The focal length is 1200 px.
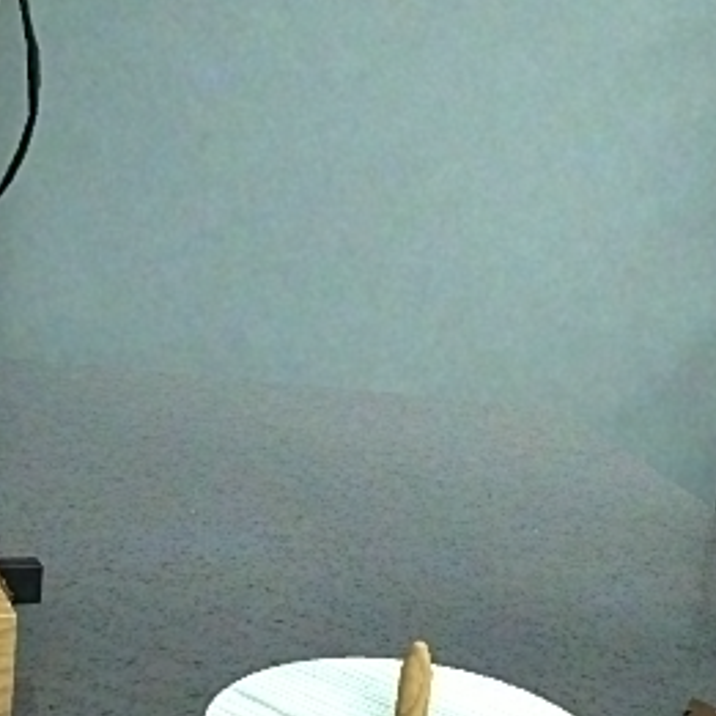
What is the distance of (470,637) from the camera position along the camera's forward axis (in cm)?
50.4

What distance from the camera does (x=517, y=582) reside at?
589 millimetres

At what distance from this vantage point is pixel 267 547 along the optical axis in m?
0.604

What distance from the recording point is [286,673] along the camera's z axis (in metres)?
0.318

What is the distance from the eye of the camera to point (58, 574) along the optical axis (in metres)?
0.528

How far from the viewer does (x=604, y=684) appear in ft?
1.535

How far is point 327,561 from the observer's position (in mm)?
592

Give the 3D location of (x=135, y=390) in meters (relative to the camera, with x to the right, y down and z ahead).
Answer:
(-0.188, 0.029, 1.013)

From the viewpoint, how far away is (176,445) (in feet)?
2.682

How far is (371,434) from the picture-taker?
0.932 meters
